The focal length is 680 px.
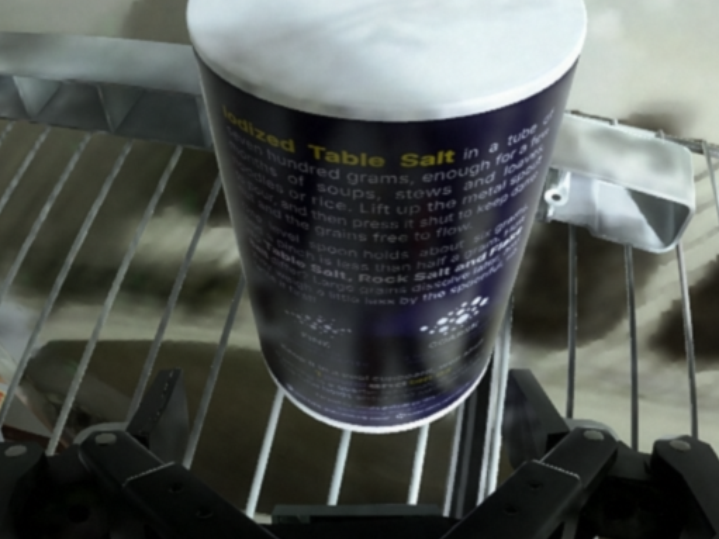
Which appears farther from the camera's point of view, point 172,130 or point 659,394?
point 659,394

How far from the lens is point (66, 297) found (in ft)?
2.09

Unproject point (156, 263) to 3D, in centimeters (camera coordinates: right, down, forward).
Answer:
(-17.1, -0.6, 55.7)

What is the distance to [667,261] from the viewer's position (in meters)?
0.44

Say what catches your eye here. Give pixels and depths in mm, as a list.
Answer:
- dark blue cylindrical container (425,127): 115 mm
- long grey bar (120,96): 303 mm

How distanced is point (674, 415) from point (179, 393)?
584 millimetres

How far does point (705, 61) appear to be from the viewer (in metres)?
0.31

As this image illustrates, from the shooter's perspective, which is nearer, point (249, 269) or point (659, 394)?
point (249, 269)

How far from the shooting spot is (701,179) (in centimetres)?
37.2

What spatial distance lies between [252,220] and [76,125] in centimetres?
20.3

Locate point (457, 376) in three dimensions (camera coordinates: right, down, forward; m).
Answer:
(0.030, 0.032, 0.203)

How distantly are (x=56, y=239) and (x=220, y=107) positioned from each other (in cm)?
48.4

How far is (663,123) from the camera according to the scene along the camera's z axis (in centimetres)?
34.7

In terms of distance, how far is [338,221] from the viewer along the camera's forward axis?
13.6cm

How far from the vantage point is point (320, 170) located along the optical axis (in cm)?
12.6

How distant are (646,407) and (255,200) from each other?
57.2 centimetres

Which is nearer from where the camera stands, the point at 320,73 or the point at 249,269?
the point at 320,73

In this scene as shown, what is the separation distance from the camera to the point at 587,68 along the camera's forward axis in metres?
0.33
